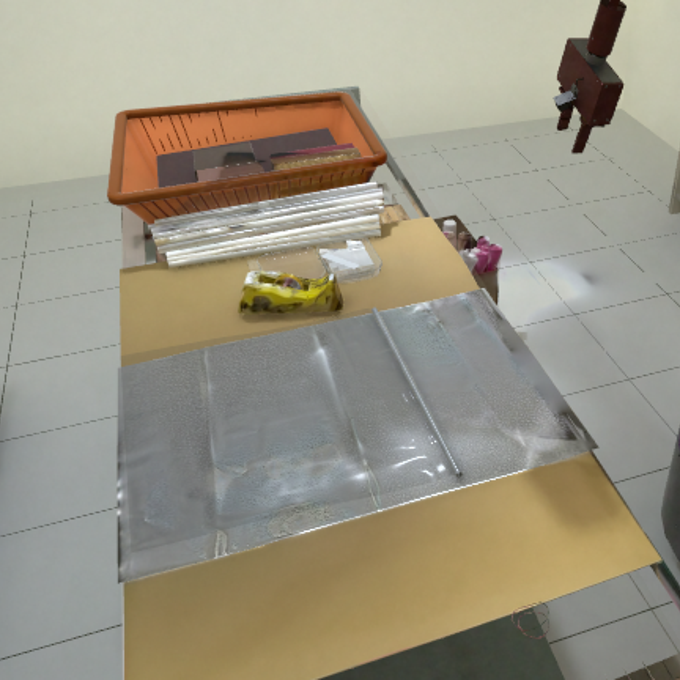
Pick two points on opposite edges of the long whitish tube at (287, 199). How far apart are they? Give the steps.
Physical size ≈ 44.0 cm
Edges: (154, 223), (377, 184)
Size in the image = √((377 - 154)² + (223 - 184)²) = 226 px
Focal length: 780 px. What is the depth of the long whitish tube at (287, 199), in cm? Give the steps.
Distance from the camera = focal length · physical size / size in the image = 780 · 44.0 / 226 = 151.9 cm
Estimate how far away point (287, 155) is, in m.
1.64
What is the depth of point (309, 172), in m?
1.55
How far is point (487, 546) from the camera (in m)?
0.98
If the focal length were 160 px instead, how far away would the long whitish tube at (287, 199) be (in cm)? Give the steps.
Distance from the camera = focal length · physical size / size in the image = 160 · 44.0 / 226 = 31.2 cm
